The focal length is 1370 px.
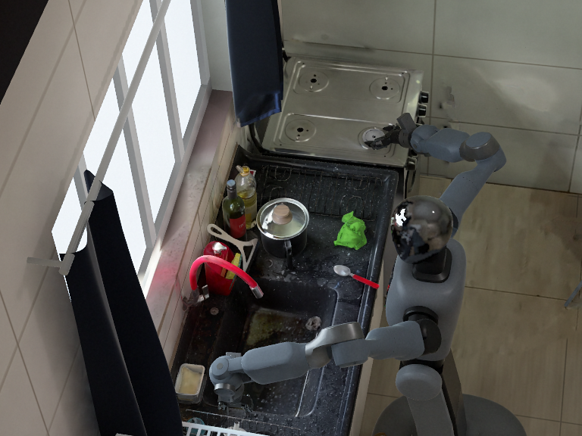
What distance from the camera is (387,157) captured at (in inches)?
190.66

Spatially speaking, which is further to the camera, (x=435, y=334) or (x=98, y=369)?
(x=435, y=334)

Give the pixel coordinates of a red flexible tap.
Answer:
(206,259)

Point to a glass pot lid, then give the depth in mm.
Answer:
[280,217], 4486 mm

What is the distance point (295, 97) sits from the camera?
5066mm

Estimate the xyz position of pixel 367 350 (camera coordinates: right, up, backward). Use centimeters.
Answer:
(20.1, -35.1, -361.6)

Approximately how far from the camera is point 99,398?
3286mm

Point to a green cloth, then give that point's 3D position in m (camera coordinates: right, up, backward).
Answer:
(355,227), at (0.214, -0.032, -4.577)

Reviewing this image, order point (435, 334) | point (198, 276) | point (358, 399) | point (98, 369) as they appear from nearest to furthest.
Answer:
point (98, 369)
point (435, 334)
point (198, 276)
point (358, 399)

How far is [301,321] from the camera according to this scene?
454.7 centimetres

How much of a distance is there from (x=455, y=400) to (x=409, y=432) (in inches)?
16.21

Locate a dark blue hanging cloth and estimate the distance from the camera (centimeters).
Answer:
(103, 268), 313.3 centimeters

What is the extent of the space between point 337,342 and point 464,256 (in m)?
0.602

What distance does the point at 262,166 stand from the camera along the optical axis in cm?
481.3

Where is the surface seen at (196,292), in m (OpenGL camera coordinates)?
(-0.293, -0.232, -4.259)

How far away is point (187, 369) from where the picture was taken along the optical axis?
4265mm

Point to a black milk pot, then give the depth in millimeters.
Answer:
[296, 244], 4538 millimeters

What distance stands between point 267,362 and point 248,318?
2.992 feet

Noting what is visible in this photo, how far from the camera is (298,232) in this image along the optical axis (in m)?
4.492

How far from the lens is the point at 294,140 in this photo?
493.0 cm

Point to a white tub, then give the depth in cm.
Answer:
(188,381), 425.6 cm

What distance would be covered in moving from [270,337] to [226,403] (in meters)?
0.627

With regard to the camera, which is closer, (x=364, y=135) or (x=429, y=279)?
(x=429, y=279)
